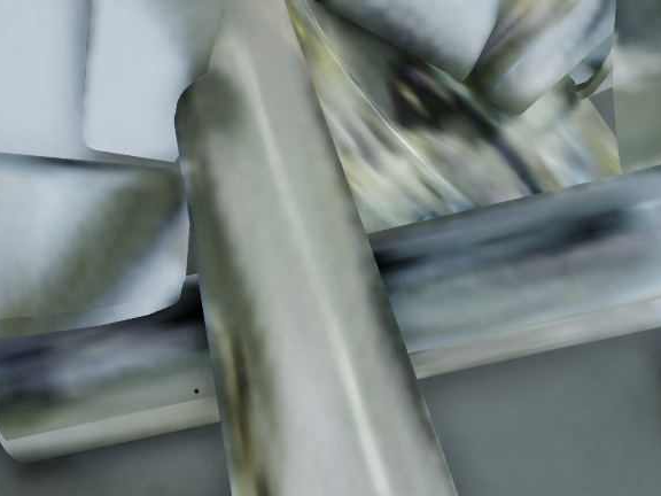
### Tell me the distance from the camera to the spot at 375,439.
0.044 metres

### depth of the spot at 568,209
0.067 metres

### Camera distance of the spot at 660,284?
0.066 metres

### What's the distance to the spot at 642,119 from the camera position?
0.091 metres

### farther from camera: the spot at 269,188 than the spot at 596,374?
no

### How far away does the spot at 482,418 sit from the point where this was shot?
0.088 metres

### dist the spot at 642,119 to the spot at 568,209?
0.029 metres

